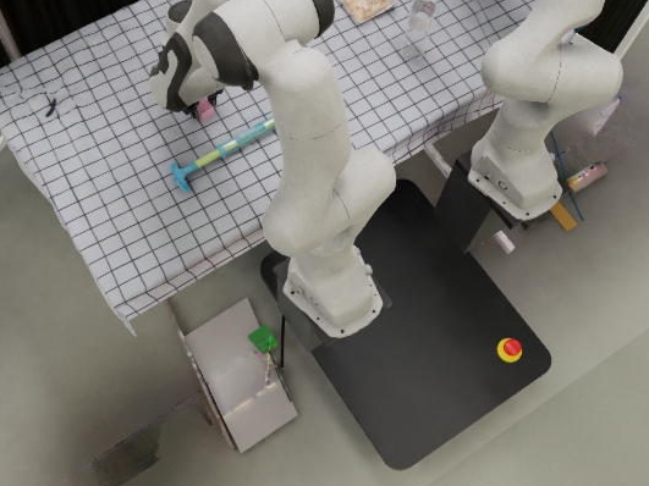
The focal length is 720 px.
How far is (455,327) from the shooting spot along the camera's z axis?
205.5 centimetres

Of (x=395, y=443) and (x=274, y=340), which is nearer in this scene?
(x=395, y=443)

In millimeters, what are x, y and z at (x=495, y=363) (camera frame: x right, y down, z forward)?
(476, 336, 2020)

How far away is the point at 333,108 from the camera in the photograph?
1.040 meters

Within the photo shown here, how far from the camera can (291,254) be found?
1.198 metres

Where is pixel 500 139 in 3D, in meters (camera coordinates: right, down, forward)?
(0.370, -0.217, 1.529)

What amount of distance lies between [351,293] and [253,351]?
766 millimetres

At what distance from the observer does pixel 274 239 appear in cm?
118.5

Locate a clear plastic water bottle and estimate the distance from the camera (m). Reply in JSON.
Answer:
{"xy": [418, 42], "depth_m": 1.724}

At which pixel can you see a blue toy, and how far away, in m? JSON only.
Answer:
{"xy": [257, 132], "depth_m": 1.659}

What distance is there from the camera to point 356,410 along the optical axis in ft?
6.386

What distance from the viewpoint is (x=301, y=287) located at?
148.0 centimetres

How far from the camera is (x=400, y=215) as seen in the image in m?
2.188

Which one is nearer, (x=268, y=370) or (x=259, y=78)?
(x=259, y=78)

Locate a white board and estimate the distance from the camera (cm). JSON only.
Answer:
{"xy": [247, 369], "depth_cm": 210.4}

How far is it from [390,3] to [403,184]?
0.588 metres

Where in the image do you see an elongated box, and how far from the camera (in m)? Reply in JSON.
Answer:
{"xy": [582, 177], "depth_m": 2.406}

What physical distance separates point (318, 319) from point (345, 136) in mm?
517

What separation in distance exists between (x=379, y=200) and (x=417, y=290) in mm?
903

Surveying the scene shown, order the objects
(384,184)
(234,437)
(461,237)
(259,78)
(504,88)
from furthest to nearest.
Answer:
1. (234,437)
2. (461,237)
3. (504,88)
4. (384,184)
5. (259,78)

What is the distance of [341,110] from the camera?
41.80 inches
